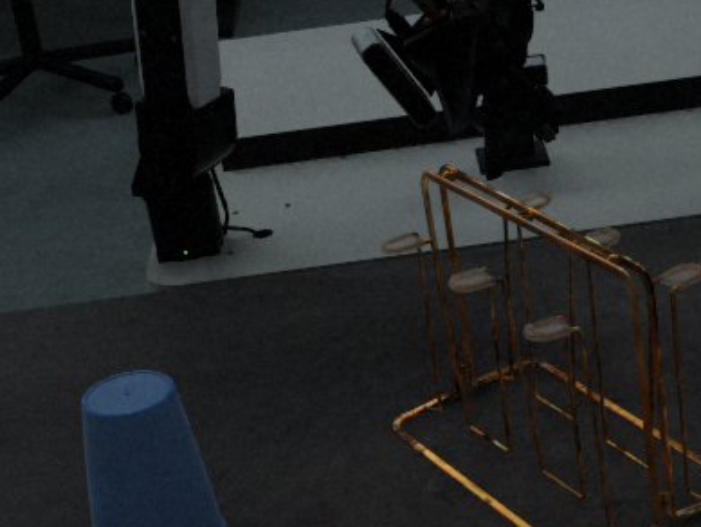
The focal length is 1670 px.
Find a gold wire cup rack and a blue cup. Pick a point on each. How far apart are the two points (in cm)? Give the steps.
Gold wire cup rack: at (554, 329), depth ≈ 93.7 cm
Blue cup: at (136, 446), depth ≈ 98.4 cm
Offset across the image ≈ 25.4 cm
Depth offset = 98.4 - 93.7 = 4.7 cm
Straight-line distance = √(offset across the image² + depth offset²) = √(25.4² + 4.7²) = 25.8 cm
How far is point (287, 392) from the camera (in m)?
1.206
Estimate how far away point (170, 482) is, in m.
0.997
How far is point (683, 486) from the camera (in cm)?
103.2
